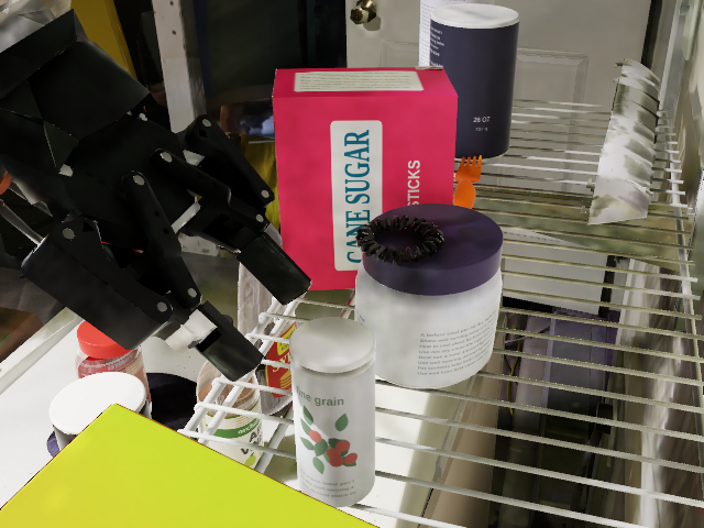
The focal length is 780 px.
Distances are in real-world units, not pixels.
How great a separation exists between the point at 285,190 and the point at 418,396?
30.3 centimetres

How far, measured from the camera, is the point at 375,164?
532 mm

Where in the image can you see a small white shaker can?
(316, 353)

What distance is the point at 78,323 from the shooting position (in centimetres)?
114.5

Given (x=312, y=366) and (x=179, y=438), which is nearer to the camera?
(x=179, y=438)

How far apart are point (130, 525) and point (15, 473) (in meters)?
0.715

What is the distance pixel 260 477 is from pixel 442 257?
0.735 ft

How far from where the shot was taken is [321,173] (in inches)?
21.02

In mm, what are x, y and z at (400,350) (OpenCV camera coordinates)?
(29, 52, 468)

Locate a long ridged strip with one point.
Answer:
(616,165)

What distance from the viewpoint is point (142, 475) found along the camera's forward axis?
248 mm

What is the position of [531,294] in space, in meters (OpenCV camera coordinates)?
(0.132, 0.022, 0.573)

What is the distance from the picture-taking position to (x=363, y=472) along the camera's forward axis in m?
0.399

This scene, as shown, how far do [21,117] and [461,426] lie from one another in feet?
0.939

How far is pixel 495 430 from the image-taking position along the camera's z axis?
451 mm

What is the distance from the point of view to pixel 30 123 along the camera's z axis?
32.7cm

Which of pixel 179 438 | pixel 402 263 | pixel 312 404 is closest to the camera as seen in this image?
pixel 179 438

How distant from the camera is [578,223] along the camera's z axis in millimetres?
731

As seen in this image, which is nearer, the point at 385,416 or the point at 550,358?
the point at 550,358
